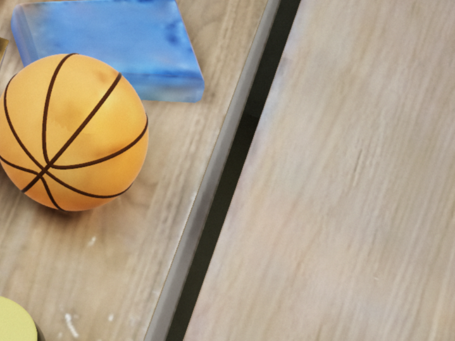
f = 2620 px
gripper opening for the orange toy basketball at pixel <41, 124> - 0.11 metres
